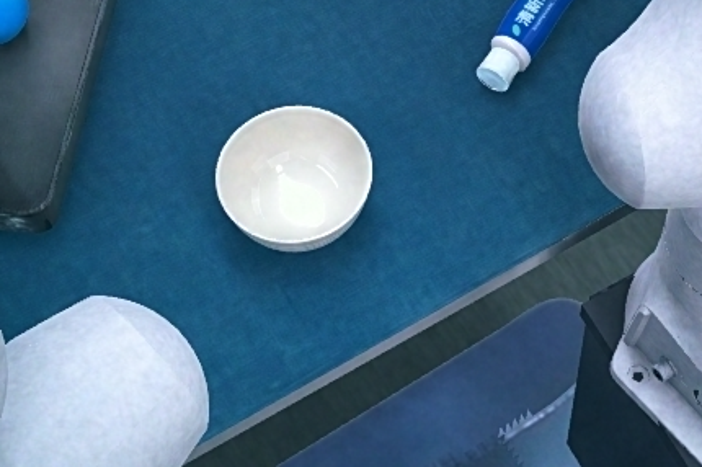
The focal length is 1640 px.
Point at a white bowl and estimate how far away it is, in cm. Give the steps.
Location: (281, 167)
Edge pixels: (215, 178), (371, 178)
Size in pixels = 371 − 215 = 156 px
Physical size ≈ 11.9 cm
Distance = focal length × physical size / size in pixels = 1640 × 11.9 / 156 = 125.1 cm
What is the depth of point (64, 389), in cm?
79.9
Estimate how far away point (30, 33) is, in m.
1.38
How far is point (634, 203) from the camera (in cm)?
93.8
